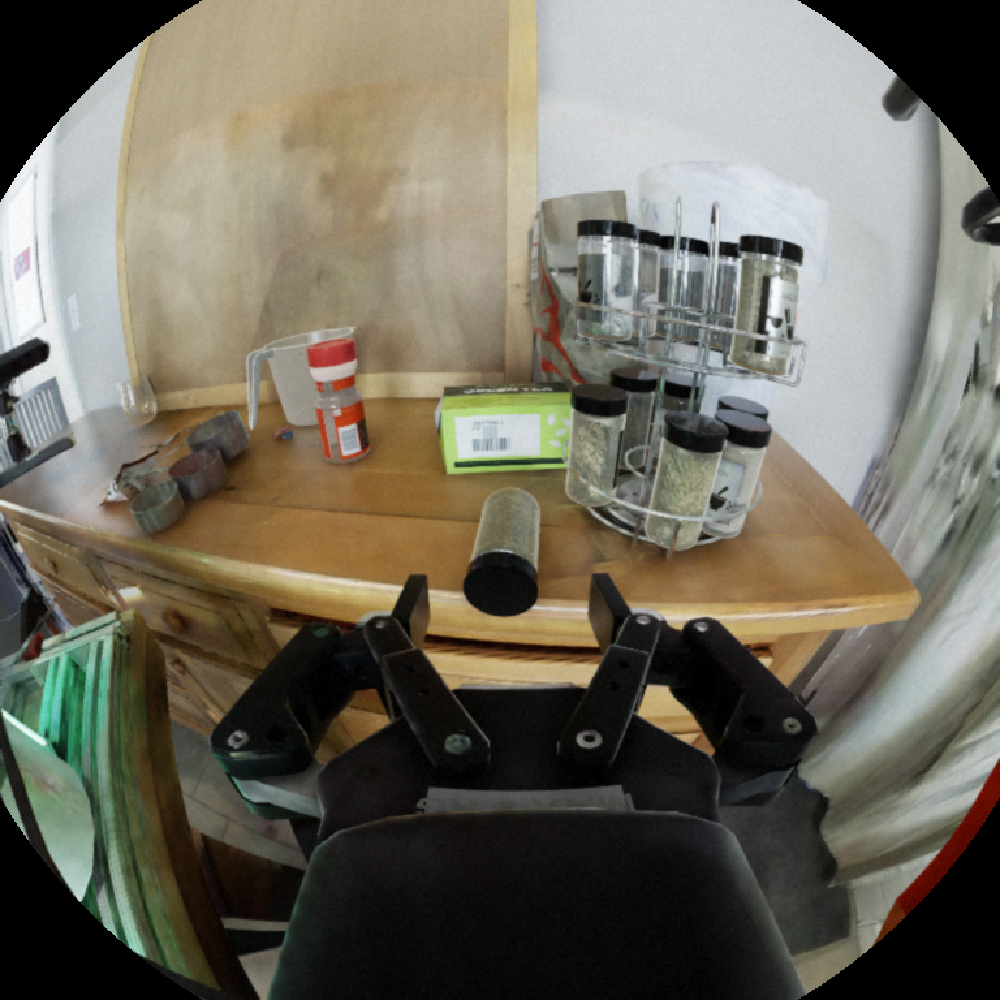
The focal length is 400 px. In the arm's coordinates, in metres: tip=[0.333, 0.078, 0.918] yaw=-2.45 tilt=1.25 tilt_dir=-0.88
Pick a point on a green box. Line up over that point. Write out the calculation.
Green box: at (479, 417)
Going straight down, the gripper lands at: (500, 854)
Offset right in the picture ≈ -0.023 m
Offset up in the picture ≈ 0.228 m
Picture right, in the arm's axes = (cos(yaw), sin(yaw)) = (cos(-2.45), sin(-2.45)) = (-0.770, -0.638)
Picture up, in the arm's axes = (-sin(yaw), cos(yaw)) = (0.638, -0.770)
Move = offset right * picture right + offset up * picture up = -0.023 * (-0.770, -0.638) + 0.228 * (0.638, -0.770) = (0.163, -0.161) m
New position = tip + move = (0.333, 0.078) + (0.163, -0.161) = (0.496, -0.083) m
Distance to move = sqrt(0.163^2 + (-0.161)^2) = 0.229 m
Lined up to begin with (within 0.02 m)? 0.229 >= 0.02, so no
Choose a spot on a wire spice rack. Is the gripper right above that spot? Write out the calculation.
Wire spice rack: at (634, 492)
Going straight down, the gripper lands at: (500, 854)
Offset right in the picture ≈ 0.119 m
Offset up in the picture ≈ 0.177 m
Picture right, in the arm's axes = (cos(yaw), sin(yaw)) = (cos(-2.45), sin(-2.45)) = (-0.770, -0.638)
Picture up, in the arm's axes = (-sin(yaw), cos(yaw)) = (0.638, -0.770)
Move = offset right * picture right + offset up * picture up = 0.119 * (-0.770, -0.638) + 0.177 * (0.638, -0.770) = (0.021, -0.212) m
New position = tip + move = (0.333, 0.078) + (0.021, -0.212) = (0.354, -0.134) m
Distance to move = sqrt(0.021^2 + (-0.212)^2) = 0.213 m
Lined up (within 0.02 m)? 0.213 >= 0.02, so no
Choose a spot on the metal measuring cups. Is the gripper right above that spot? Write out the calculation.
Metal measuring cups: at (228, 430)
Going straight down, the gripper lands at: (500, 854)
Offset right in the picture ≈ -0.334 m
Offset up in the picture ≈ 0.268 m
Picture right, in the arm's axes = (cos(yaw), sin(yaw)) = (cos(-2.45), sin(-2.45)) = (-0.770, -0.638)
Picture up, in the arm's axes = (-sin(yaw), cos(yaw)) = (0.638, -0.770)
Move = offset right * picture right + offset up * picture up = -0.334 * (-0.770, -0.638) + 0.268 * (0.638, -0.770) = (0.428, 0.007) m
New position = tip + move = (0.333, 0.078) + (0.428, 0.007) = (0.761, 0.085) m
Distance to move = sqrt(0.428^2 + 0.007^2) = 0.428 m
Lined up (within 0.02 m)? 0.428 >= 0.02, so no
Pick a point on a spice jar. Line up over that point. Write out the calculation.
Spice jar: at (591, 452)
Going straight down, the gripper lands at: (500, 854)
Offset right in the picture ≈ 0.065 m
Offset up in the picture ≈ 0.146 m
Picture right, in the arm's axes = (cos(yaw), sin(yaw)) = (cos(-2.45), sin(-2.45)) = (-0.770, -0.638)
Picture up, in the arm's axes = (-sin(yaw), cos(yaw)) = (0.638, -0.770)
Move = offset right * picture right + offset up * picture up = 0.065 * (-0.770, -0.638) + 0.146 * (0.638, -0.770) = (0.043, -0.154) m
New position = tip + move = (0.333, 0.078) + (0.043, -0.154) = (0.376, -0.076) m
Distance to move = sqrt(0.043^2 + (-0.154)^2) = 0.160 m
Lined up to begin with (within 0.02 m)? 0.160 >= 0.02, so no
